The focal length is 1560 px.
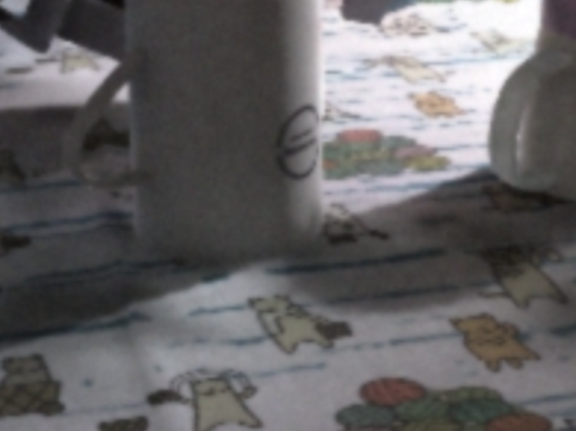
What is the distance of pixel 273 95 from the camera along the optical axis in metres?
0.609

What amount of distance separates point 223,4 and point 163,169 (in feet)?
0.241

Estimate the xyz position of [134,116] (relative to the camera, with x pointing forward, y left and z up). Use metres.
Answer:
(0.631, 0.061, 0.039)

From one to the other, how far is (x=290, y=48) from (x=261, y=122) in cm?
3.1

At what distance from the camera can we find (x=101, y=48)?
719 mm

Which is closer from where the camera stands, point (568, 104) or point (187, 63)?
point (187, 63)

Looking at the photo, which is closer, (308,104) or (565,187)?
(308,104)

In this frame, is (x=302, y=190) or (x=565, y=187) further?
(x=565, y=187)

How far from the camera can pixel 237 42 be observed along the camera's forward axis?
0.596 metres

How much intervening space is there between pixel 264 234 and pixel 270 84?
62mm

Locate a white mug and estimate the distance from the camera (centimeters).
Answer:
(249, 134), 61.1 centimeters

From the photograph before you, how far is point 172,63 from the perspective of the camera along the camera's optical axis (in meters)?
0.603

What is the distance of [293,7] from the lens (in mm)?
603

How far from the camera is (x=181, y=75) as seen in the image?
603 mm

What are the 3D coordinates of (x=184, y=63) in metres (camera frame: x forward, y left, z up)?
(0.601, 0.039, 0.058)

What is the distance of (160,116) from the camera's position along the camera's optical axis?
2.018 ft

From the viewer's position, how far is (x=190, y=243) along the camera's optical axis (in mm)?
629

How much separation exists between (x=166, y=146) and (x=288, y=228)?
5.9 cm
